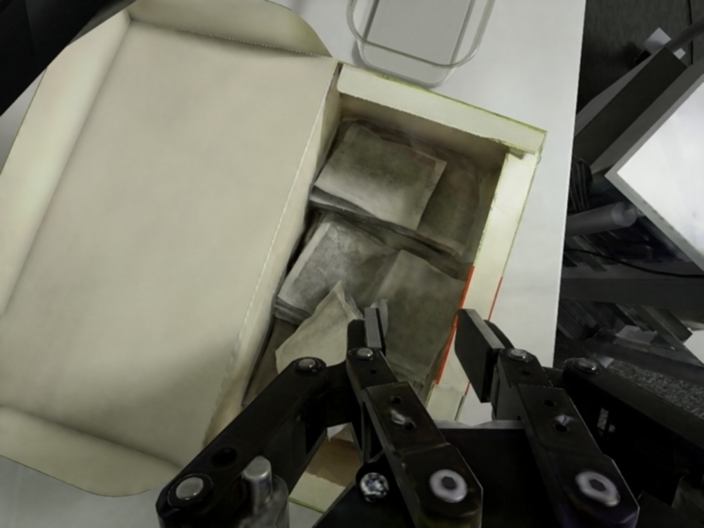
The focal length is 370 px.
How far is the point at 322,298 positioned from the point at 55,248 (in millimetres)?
160

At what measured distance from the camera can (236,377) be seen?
0.792 ft

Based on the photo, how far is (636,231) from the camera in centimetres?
73.1

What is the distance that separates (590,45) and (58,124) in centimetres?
158.1

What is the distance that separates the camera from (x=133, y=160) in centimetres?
21.8

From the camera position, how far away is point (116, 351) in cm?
21.0

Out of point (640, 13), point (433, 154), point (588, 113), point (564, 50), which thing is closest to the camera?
point (433, 154)

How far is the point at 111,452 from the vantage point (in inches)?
7.98

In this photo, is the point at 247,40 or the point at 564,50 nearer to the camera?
the point at 247,40

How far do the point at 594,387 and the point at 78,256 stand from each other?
252 millimetres

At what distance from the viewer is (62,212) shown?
0.214 m

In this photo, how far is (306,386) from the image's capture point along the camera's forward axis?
0.338 feet

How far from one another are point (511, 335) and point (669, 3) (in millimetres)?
1631

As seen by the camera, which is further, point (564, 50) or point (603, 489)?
point (564, 50)

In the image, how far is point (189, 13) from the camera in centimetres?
21.6

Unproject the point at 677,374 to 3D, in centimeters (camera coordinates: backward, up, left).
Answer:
(-80.3, -23.8, -70.3)

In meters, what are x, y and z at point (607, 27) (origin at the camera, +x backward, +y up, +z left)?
(-1.264, 0.805, -0.868)
